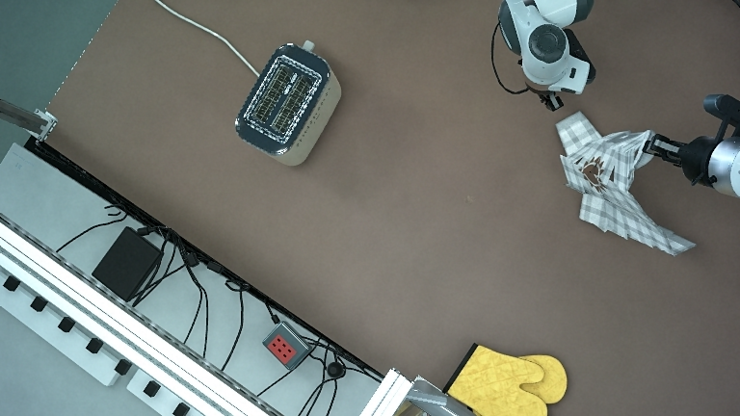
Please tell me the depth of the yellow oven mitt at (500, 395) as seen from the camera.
Approximately 2.00 metres
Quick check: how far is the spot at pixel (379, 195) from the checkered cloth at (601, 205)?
Approximately 0.52 metres
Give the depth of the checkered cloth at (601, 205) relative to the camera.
Approximately 2.01 metres
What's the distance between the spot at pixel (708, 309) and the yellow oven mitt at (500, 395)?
Approximately 0.50 metres
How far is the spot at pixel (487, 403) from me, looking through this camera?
Approximately 2.00 metres
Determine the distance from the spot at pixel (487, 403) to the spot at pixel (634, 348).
Approximately 0.35 metres
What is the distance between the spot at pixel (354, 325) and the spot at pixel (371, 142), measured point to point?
Approximately 0.44 metres
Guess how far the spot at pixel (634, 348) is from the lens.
Approximately 2.00 metres
